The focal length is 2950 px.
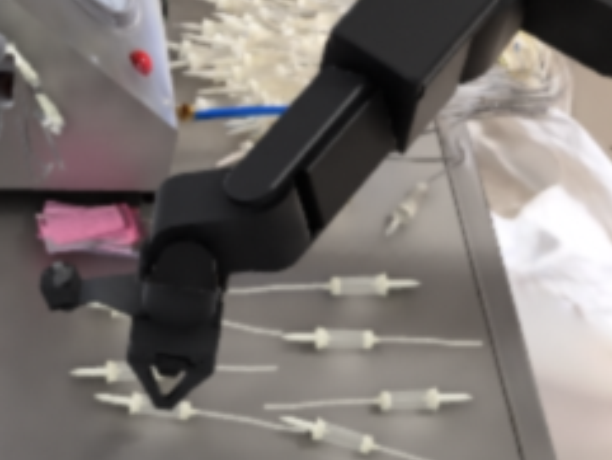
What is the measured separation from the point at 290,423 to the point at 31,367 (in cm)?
21.2

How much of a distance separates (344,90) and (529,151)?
1.08 metres

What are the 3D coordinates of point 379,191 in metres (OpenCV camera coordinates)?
(0.064, -0.033, 2.568)

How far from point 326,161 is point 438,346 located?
0.30 metres

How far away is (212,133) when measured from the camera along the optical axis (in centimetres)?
259.4

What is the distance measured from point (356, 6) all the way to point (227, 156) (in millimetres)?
367

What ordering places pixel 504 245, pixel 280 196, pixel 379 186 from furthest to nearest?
1. pixel 504 245
2. pixel 379 186
3. pixel 280 196

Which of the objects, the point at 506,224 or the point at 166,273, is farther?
the point at 506,224

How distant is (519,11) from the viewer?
2.34 meters

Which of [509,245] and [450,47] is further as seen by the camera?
[509,245]

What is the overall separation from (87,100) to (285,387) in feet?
0.94

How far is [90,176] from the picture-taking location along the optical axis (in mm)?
2479

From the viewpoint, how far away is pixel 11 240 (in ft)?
8.08

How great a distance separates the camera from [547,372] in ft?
10.32

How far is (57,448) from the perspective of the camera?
2.30m

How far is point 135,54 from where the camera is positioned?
2457 mm

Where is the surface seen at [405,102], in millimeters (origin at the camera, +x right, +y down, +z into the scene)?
(75, -96, 2233)

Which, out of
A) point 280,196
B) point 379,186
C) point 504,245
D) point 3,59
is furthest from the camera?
point 504,245

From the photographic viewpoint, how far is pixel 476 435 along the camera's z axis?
2.37 metres

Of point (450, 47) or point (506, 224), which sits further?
point (506, 224)

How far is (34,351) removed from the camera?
93.46 inches

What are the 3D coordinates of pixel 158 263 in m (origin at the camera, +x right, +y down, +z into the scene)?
(-0.109, 0.024, 2.187)

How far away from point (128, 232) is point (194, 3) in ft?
1.11
